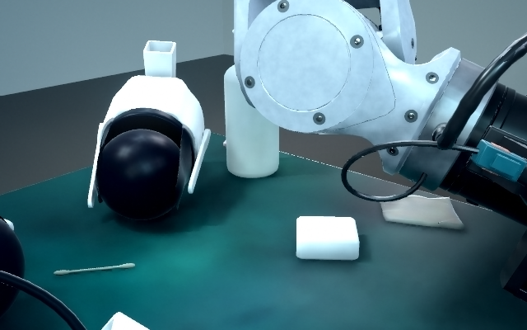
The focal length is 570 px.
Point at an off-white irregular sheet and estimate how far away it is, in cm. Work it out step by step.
Pixel: (429, 211)
Opposite edges: (381, 205), (456, 213)
Span in pixels = sqrt((456 - 381)^2 + (213 - 205)^2) = 75 px
True span: about 7.9 cm
Distance = focal length * true span / span in pixels = 570 * 7.9 / 75 = 60.0 cm
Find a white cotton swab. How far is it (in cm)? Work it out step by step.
Pixel: (125, 266)
Opposite edges: (53, 273), (134, 265)
Span in pixels = sqrt((134 - 53)^2 + (273 - 265)^2) = 81 px
True span: about 7.1 cm
Distance = focal length * true span / span in pixels = 570 * 7.1 / 81 = 50.0 cm
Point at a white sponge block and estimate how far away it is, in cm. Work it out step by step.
Pixel: (328, 244)
Opposite edges: (296, 238), (358, 238)
Span in pixels = 358 - 296 = 62 px
True span: about 5.7 cm
Distance = focal length * true span / span in pixels = 570 * 5.7 / 62 = 52.4 cm
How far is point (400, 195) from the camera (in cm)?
31.7
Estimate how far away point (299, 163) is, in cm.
76.6
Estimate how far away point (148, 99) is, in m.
0.627
